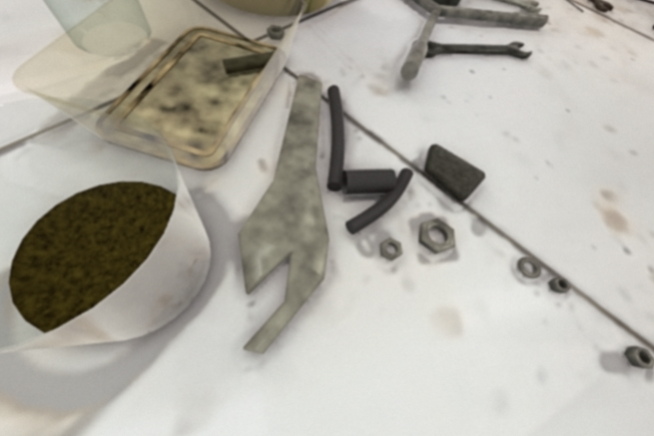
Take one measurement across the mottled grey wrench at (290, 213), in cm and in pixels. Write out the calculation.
True size ≈ 4.3 cm
Edges: (249, 215), (324, 212)
Size in pixels = √((324 - 249)² + (215 - 212)²) = 75 px
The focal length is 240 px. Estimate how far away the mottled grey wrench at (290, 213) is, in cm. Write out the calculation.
Distance from the camera = focal length · true size / size in pixels = 240 · 4.3 / 75 = 13.8 cm
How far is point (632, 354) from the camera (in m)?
0.130
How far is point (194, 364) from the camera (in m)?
0.114
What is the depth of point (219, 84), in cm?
18.7
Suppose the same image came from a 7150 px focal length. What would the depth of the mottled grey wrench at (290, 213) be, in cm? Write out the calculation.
Distance from the camera = focal length · true size / size in pixels = 7150 · 4.3 / 75 = 409.9 cm
